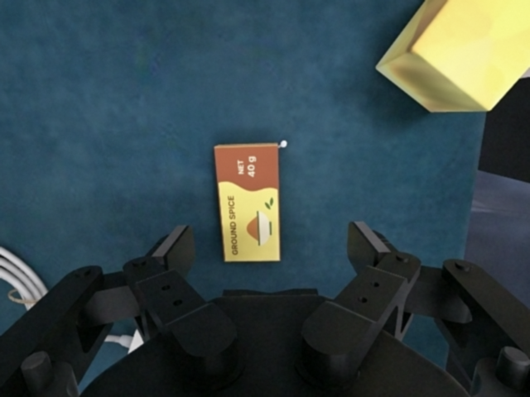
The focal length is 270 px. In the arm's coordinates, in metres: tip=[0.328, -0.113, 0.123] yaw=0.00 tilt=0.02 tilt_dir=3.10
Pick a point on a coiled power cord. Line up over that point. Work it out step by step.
Coiled power cord: at (21, 271)
Spot straight below the gripper: (272, 187)
Gap right in the picture: about -0.291 m
Gap up in the picture: about -0.096 m
Picture right, in the arm's axes = (cos(yaw), sin(yaw)) = (cos(0.00), sin(0.00)) = (1.000, 0.000)
Picture up, in the arm's axes = (-sin(yaw), cos(yaw)) = (0.000, 1.000)
Move = gap right * picture right + gap up * picture up = -0.291 * (1.000, 0.000) + (-0.096) * (0.000, 1.000) = (-0.291, -0.096) m
Target = tip + move = (0.328, -0.113) + (-0.291, -0.096) = (0.037, -0.209) m
Length of the move = sqrt((-0.291)^2 + (-0.096)^2) = 0.306 m
Already lined up (within 0.02 m)? 0.306 >= 0.02, so no
